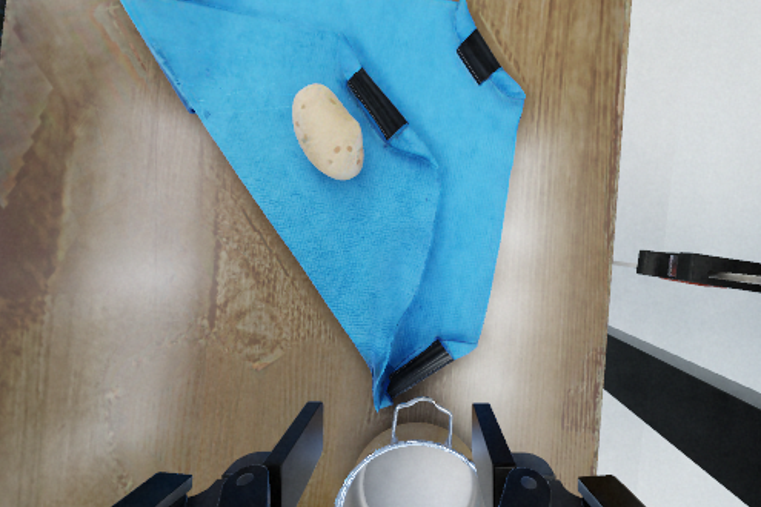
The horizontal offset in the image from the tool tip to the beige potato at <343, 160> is 3.6 cm left.
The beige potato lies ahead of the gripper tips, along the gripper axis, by 4.1 cm.
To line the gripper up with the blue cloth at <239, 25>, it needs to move 11.7 cm left.
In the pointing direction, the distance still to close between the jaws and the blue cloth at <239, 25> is 6.8 cm.
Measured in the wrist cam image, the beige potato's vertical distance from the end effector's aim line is 12.5 cm up.
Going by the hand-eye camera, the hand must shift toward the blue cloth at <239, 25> up.
